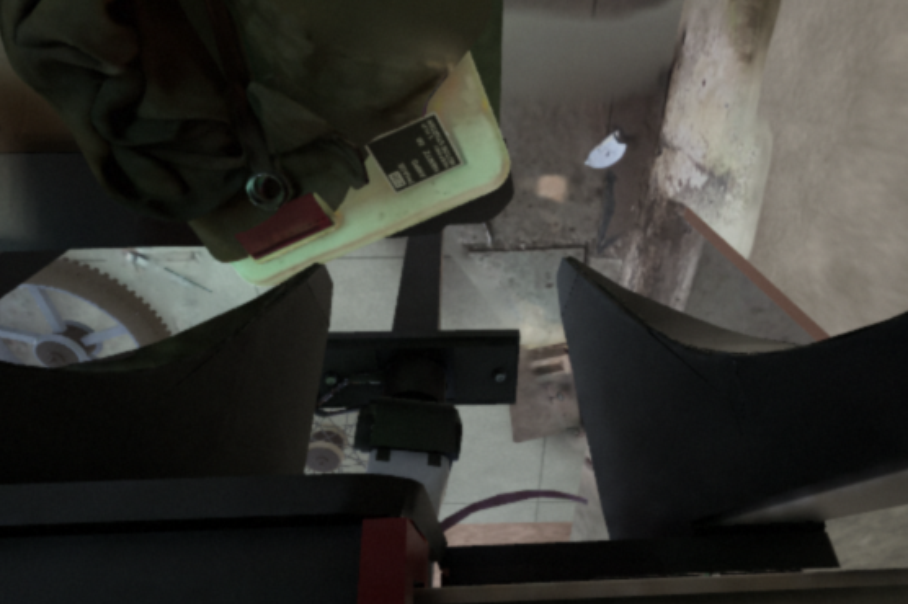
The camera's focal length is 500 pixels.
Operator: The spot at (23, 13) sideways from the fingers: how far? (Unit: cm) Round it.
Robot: 19 cm to the left
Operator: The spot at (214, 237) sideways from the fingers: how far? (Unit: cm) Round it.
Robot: 16 cm to the left
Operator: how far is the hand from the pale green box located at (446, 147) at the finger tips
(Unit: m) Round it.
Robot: 0.19 m
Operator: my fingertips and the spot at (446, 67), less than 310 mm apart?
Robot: Yes
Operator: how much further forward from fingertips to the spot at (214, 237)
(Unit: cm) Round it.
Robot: 13 cm
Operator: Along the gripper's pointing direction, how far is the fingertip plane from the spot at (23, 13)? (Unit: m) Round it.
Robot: 0.15 m
